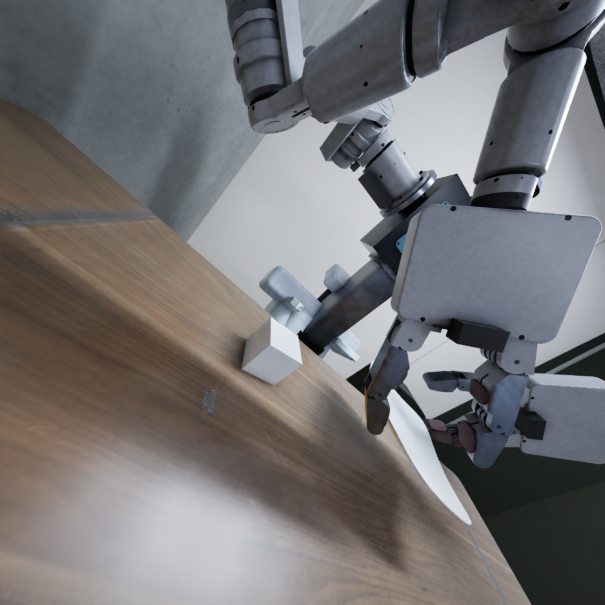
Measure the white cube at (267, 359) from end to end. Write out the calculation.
Physical size ≈ 9.1 cm
Opposite edges: (256, 376), (289, 329)
Apparent size = √((289 - 256)² + (376 - 329)²) = 57 px
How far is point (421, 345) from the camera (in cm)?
23.1
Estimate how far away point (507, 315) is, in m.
0.20
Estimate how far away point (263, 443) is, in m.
0.24
